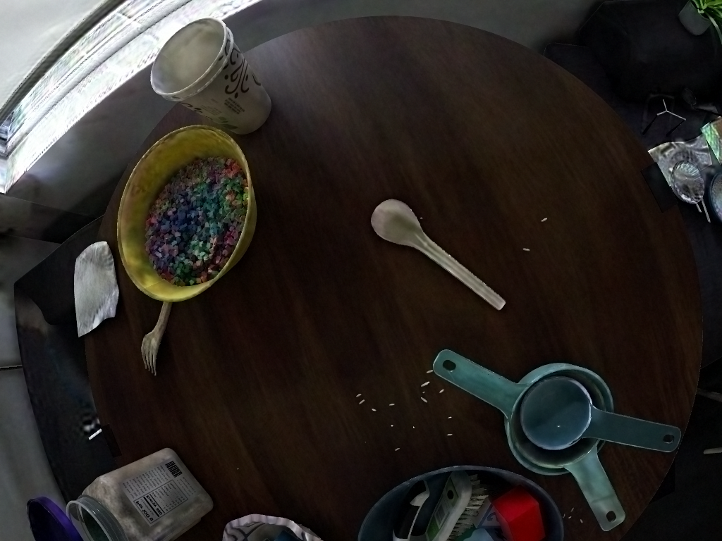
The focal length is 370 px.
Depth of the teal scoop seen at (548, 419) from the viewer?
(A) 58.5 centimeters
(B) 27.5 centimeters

B

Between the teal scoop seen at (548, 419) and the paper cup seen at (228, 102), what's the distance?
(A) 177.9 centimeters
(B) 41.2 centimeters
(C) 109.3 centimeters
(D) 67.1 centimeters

B

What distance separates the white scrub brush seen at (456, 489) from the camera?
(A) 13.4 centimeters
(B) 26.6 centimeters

B

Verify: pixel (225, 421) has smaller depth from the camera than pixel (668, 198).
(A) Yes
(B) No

B

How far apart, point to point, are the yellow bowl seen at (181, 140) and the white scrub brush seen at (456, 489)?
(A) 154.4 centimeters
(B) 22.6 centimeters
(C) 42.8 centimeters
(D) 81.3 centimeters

C

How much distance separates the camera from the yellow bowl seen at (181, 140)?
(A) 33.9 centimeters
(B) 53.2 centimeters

A

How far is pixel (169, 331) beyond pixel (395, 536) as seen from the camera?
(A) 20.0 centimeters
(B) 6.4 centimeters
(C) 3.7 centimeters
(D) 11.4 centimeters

D

